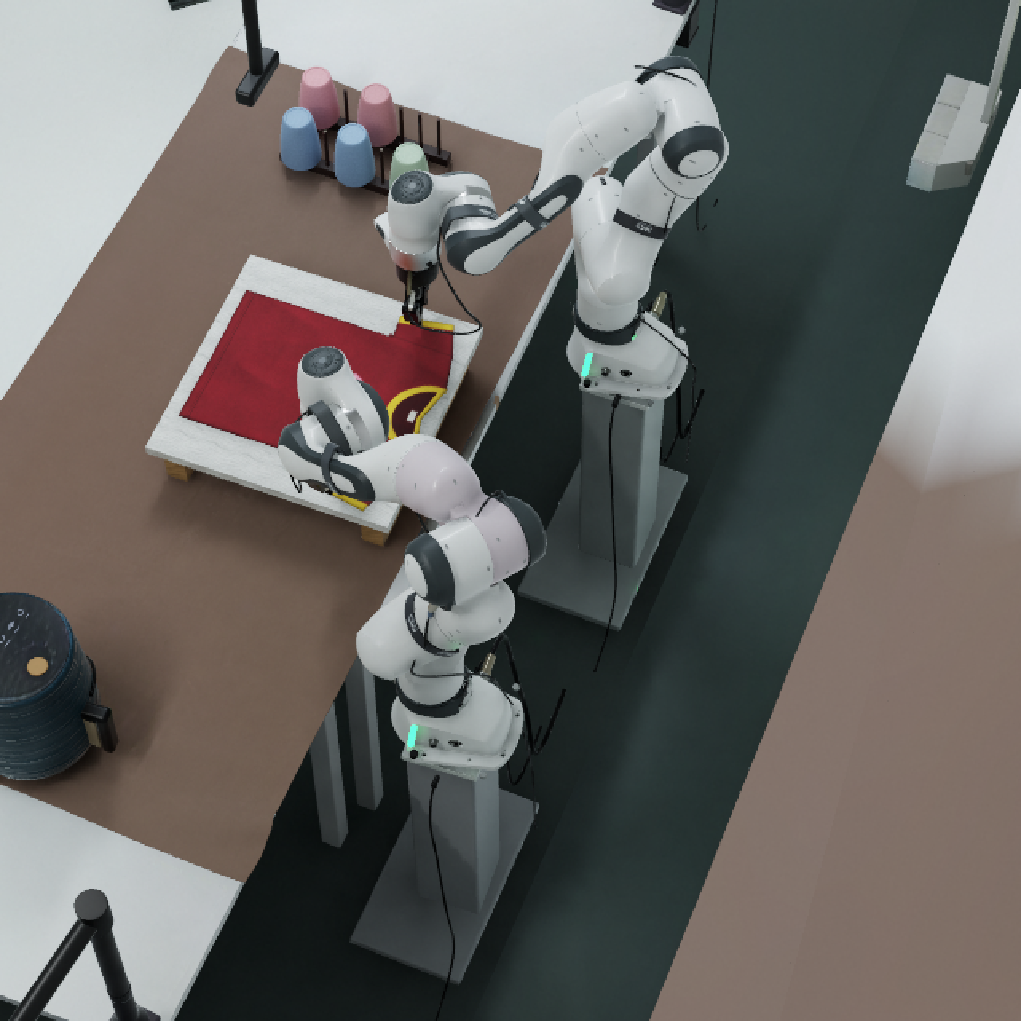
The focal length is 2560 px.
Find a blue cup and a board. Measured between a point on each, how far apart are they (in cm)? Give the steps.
Blue cup: pixel (362, 163), depth ≈ 478.7 cm
Board: pixel (201, 450), depth ≈ 441.7 cm
Offset across the image ≈ 60.2 cm
Depth offset = 478.7 - 441.7 = 37.0 cm
Distance = √(offset across the image² + depth offset²) = √(60.2² + 37.0²) = 70.7 cm
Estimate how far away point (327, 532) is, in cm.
445.7
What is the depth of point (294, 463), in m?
4.010
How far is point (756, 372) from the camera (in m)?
5.558
